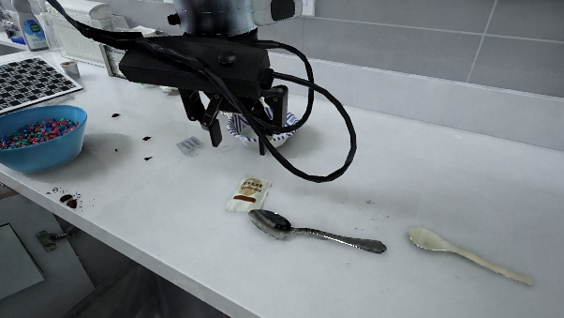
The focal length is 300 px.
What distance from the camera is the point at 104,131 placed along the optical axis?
668mm

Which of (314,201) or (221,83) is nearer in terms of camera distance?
(221,83)

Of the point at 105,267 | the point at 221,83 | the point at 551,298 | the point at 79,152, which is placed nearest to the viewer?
the point at 221,83

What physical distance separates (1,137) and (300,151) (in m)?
0.567

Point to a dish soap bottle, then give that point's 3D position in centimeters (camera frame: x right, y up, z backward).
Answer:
(34, 43), at (-96.6, 45.0, -117.9)

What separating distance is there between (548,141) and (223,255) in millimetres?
687

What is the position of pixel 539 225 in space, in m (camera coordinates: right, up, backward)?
(0.383, -0.099, -0.442)

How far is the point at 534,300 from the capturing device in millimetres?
346

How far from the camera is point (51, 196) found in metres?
0.491

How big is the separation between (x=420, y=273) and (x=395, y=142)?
327mm

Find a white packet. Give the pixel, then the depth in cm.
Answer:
(247, 197), 48.0 cm

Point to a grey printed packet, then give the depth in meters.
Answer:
(185, 146), 0.614 meters

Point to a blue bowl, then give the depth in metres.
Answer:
(27, 160), 0.513 metres

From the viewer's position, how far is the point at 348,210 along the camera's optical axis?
1.531ft

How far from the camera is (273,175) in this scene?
53.9 cm

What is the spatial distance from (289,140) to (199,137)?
7.74 inches

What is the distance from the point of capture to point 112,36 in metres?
0.271

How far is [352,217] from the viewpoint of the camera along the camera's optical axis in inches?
17.92

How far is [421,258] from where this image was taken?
0.394m

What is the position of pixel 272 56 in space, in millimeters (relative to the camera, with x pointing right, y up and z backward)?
(-27, 283, -831)

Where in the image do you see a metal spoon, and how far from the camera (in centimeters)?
(273, 225), 43.4 centimeters

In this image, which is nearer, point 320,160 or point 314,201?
point 314,201
